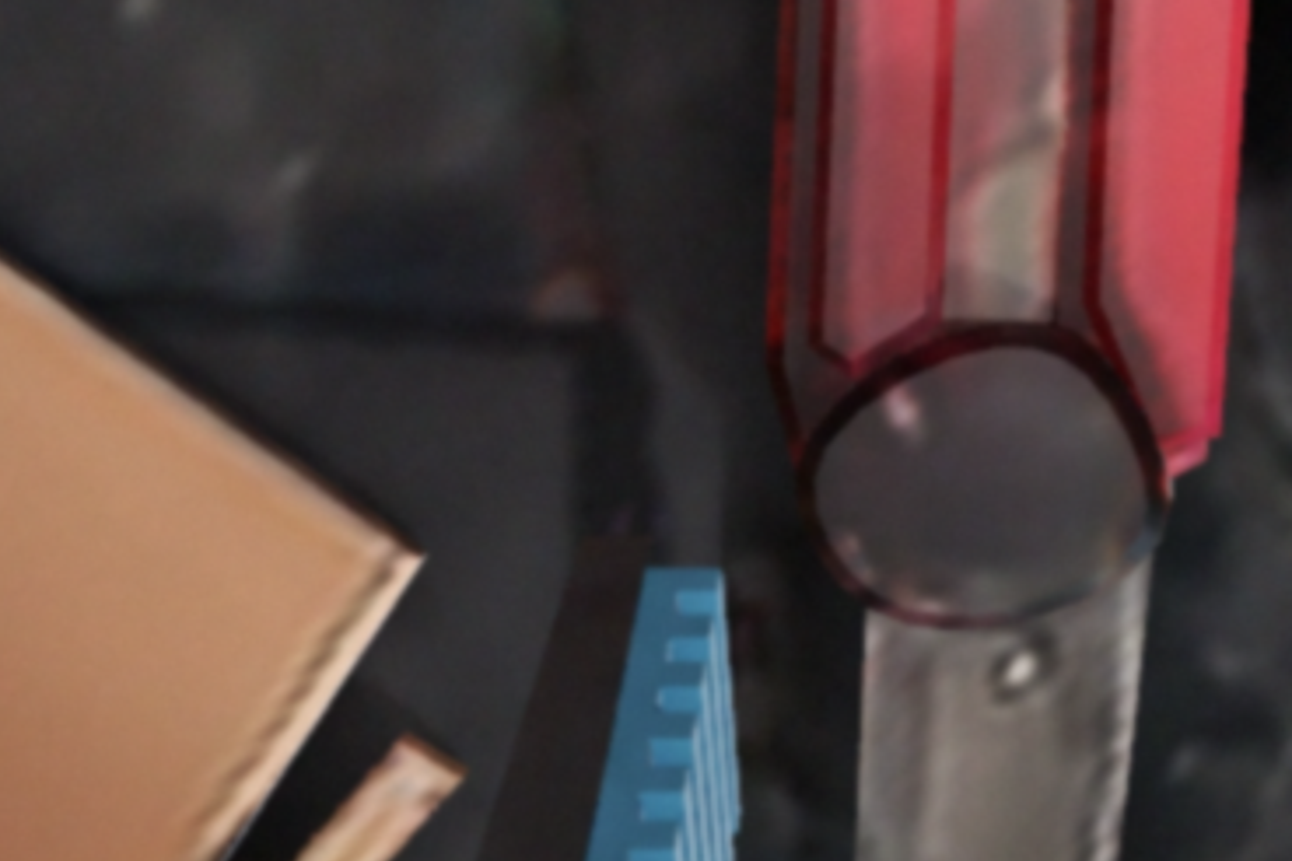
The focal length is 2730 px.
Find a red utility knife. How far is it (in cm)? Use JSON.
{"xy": [1020, 278], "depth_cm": 20.5}
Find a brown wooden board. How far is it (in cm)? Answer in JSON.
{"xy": [26, 558], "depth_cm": 22.2}
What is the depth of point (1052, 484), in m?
0.20
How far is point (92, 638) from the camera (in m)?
0.22
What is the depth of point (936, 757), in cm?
21.7
